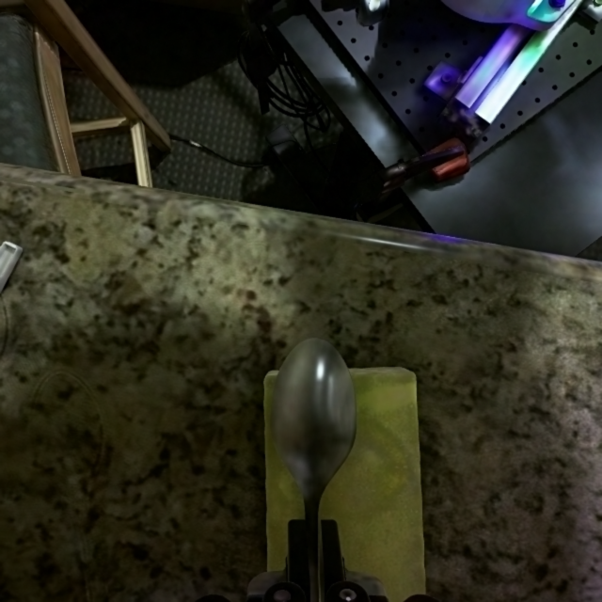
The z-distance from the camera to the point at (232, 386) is 18.5 centimeters.
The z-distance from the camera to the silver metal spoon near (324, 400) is 13.5 centimeters.
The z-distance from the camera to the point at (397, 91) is 41.7 centimeters.
